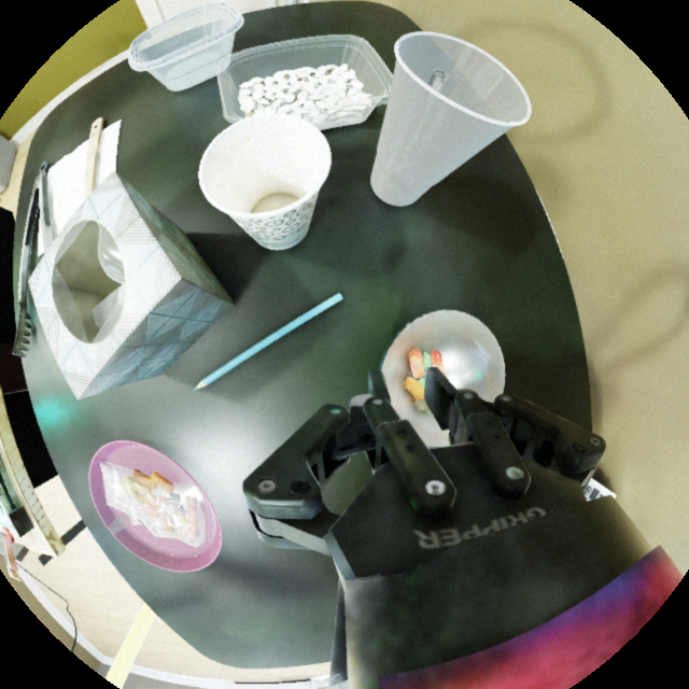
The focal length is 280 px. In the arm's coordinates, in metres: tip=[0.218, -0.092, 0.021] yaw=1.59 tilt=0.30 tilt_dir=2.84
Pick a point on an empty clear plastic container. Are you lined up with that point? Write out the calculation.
Empty clear plastic container: at (199, 58)
Spot straight below the gripper: (381, 373)
Error right in the image ≈ -0.206 m
Error up in the image ≈ 0.392 m
Image right, in the arm's axes = (cos(yaw), sin(yaw)) = (cos(1.59), sin(1.59)) = (-0.019, 1.000)
Image up, in the arm's axes = (-sin(yaw), cos(yaw)) = (-1.000, -0.019)
Move = error right × image right + error up × image up = -0.206 × (-0.019, 1.000) + 0.392 × (-1.000, -0.019) = (-0.388, -0.213) m
Target = tip + move = (0.218, -0.092) + (-0.388, -0.213) = (-0.170, -0.305) m
Length of the move = √((-0.388)² + (-0.213)²) = 0.443 m
Lined up (within 0.02 m)? 0.443 ≥ 0.02, so no
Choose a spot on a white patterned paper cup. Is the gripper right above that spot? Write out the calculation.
White patterned paper cup: at (282, 180)
Spot straight below the gripper: (381, 373)
Error right in the image ≈ -0.081 m
Error up in the image ≈ 0.180 m
Image right, in the arm's axes = (cos(yaw), sin(yaw)) = (cos(1.59), sin(1.59)) = (-0.019, 1.000)
Image up, in the arm's axes = (-sin(yaw), cos(yaw)) = (-1.000, -0.019)
Move = error right × image right + error up × image up = -0.081 × (-0.019, 1.000) + 0.180 × (-1.000, -0.019) = (-0.178, -0.084) m
Target = tip + move = (0.218, -0.092) + (-0.178, -0.084) = (0.040, -0.176) m
Length of the move = √((-0.178)² + (-0.084)²) = 0.197 m
Lined up (within 0.02 m)? 0.197 ≥ 0.02, so no
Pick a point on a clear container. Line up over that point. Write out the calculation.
Clear container: at (285, 53)
Spot straight below the gripper: (381, 373)
Error right in the image ≈ -0.091 m
Error up in the image ≈ 0.373 m
Image right, in the arm's axes = (cos(yaw), sin(yaw)) = (cos(1.59), sin(1.59)) = (-0.019, 1.000)
Image up, in the arm's axes = (-sin(yaw), cos(yaw)) = (-1.000, -0.019)
Move = error right × image right + error up × image up = -0.091 × (-0.019, 1.000) + 0.373 × (-1.000, -0.019) = (-0.371, -0.098) m
Target = tip + move = (0.218, -0.092) + (-0.371, -0.098) = (-0.153, -0.190) m
Length of the move = √((-0.371)² + (-0.098)²) = 0.384 m
Already lined up (within 0.02 m)? 0.384 ≥ 0.02, so no
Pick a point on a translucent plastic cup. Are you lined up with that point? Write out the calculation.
Translucent plastic cup: at (430, 142)
Spot straight below the gripper: (381, 373)
Error right in the image ≈ 0.024 m
Error up in the image ≈ 0.158 m
Image right, in the arm's axes = (cos(yaw), sin(yaw)) = (cos(1.59), sin(1.59)) = (-0.019, 1.000)
Image up, in the arm's axes = (-sin(yaw), cos(yaw)) = (-1.000, -0.019)
Move = error right × image right + error up × image up = 0.024 × (-0.019, 1.000) + 0.158 × (-1.000, -0.019) = (-0.158, 0.021) m
Target = tip + move = (0.218, -0.092) + (-0.158, 0.021) = (0.060, -0.071) m
Length of the move = √((-0.158)² + 0.021²) = 0.159 m
Lined up (within 0.02 m)? 0.159 ≥ 0.02, so no
